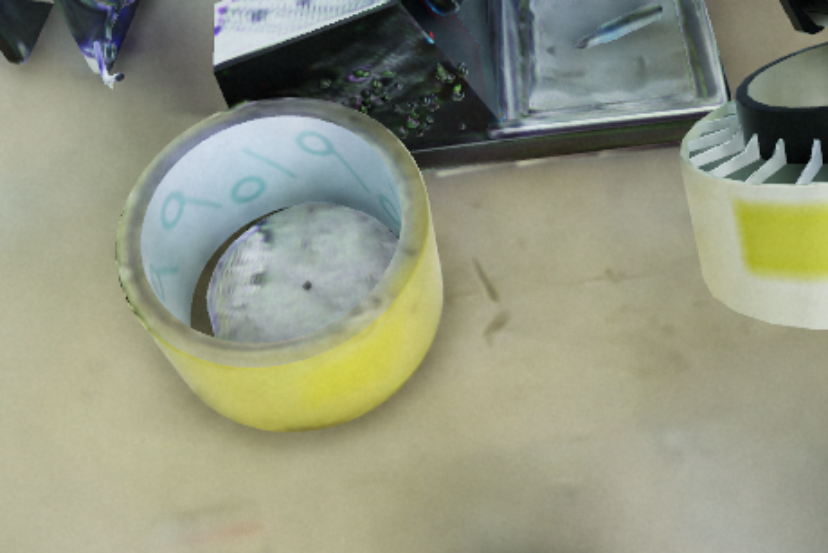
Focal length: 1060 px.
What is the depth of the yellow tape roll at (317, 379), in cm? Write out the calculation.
Actual size ~ 9.9 cm
Opposite edges: (198, 122), (384, 401)
Size in the image = sqrt((384 - 198)**2 + (401 - 122)**2) = 335 px
Depth = focal length * actual size / size in the image = 1060 * 9.9 / 335 = 31.3 cm
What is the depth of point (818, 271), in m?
0.179
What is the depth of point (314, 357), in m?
0.275
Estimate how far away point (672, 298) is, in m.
0.324
